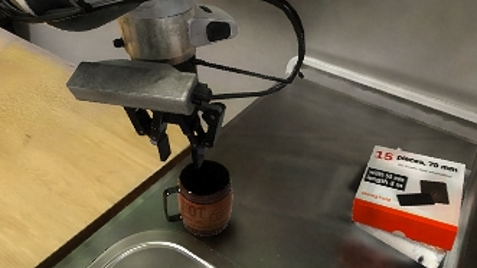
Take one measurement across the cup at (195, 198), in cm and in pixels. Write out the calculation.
Real size ≈ 11.7 cm
Edges: (162, 198), (233, 198)
Apparent size = 233 − 162 = 71 px
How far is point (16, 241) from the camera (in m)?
0.635
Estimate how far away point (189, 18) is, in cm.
40.5
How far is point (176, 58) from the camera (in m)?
0.420
